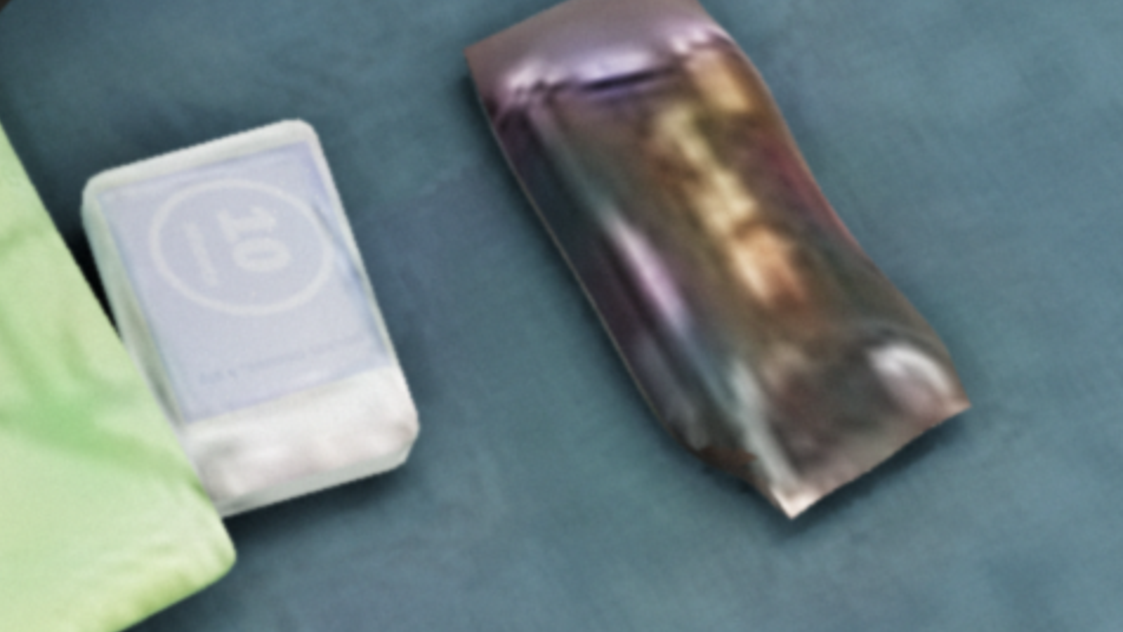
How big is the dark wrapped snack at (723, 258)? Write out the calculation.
True size ~ 12.1 cm
Edges: (565, 2), (859, 476)
Size in the image = sqrt((859 - 565)**2 + (476 - 2)**2) = 558 px
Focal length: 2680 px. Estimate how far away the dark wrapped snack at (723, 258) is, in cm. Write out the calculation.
Depth = focal length * true size / size in the image = 2680 * 12.1 / 558 = 58.1 cm
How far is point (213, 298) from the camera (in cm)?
54.2
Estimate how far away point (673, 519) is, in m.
0.564
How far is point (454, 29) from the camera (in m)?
0.589
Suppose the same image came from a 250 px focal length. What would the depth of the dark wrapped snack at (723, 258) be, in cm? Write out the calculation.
Depth = focal length * true size / size in the image = 250 * 12.1 / 558 = 5.4 cm
